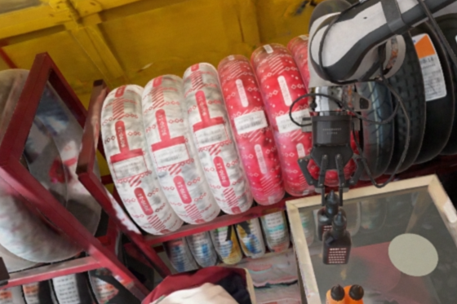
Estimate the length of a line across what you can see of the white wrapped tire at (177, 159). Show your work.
Actual size ~ 46.3 cm
Edge pixels: (154, 78), (197, 224)
Size in pixels = sqrt((197 - 154)**2 + (224 - 78)**2) = 152 px
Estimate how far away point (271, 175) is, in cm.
107.5
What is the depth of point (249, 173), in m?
1.08
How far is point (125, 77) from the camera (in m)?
1.47
